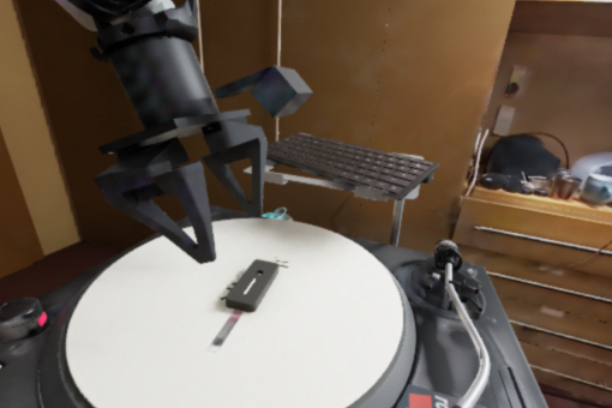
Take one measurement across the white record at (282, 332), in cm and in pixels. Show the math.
True size ~ 26.9 cm
Endpoints: (67, 332), (402, 332)
Apparent size = 402 - 67 = 335 px
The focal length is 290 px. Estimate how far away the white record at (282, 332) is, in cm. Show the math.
Depth = focal length * true size / apparent size = 290 * 26.9 / 335 = 23.3 cm
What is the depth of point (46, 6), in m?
1.35
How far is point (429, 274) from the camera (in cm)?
33.3
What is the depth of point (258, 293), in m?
0.27
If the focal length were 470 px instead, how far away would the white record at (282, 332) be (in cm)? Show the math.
Depth = focal length * true size / apparent size = 470 * 26.9 / 335 = 37.7 cm
